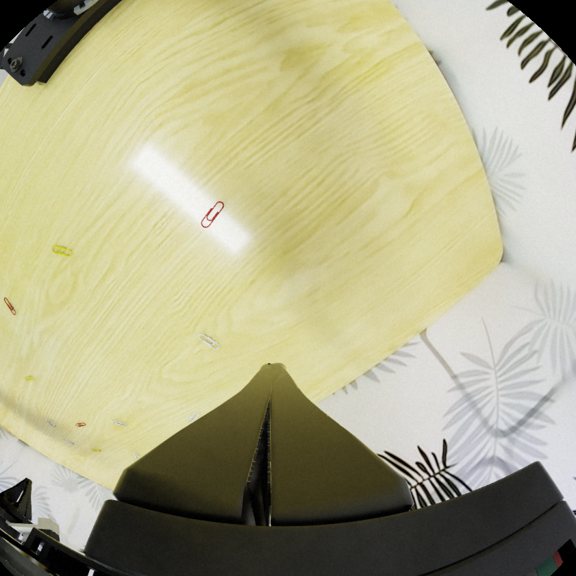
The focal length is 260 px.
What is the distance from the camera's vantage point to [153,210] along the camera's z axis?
0.683 feet

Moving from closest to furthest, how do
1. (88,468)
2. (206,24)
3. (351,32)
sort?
(206,24) → (351,32) → (88,468)

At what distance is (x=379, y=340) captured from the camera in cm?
32.9

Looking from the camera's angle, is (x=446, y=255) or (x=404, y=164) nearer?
(x=404, y=164)

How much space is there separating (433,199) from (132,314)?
35.3 cm

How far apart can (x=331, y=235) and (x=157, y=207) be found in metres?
0.165

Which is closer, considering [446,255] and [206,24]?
[206,24]

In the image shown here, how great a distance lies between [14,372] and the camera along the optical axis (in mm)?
244

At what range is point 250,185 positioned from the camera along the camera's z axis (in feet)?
0.710

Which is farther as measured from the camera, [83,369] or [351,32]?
[83,369]

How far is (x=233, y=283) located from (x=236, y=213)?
0.070m

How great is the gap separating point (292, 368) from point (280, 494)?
30.7 centimetres

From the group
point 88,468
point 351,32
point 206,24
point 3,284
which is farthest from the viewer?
point 88,468

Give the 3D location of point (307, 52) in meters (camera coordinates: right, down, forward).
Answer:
(0.019, -0.209, 0.166)

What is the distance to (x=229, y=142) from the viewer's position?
196 mm

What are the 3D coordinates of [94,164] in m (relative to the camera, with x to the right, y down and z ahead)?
(-0.173, -0.117, 0.174)

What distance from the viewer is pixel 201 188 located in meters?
0.209

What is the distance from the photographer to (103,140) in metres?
0.167

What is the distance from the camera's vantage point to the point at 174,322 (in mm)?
263

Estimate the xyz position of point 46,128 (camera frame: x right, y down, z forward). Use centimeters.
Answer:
(-22.8, -16.0, 14.1)

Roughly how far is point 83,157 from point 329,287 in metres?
0.282

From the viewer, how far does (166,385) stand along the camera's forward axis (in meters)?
0.302

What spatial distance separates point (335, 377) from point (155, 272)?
266 millimetres
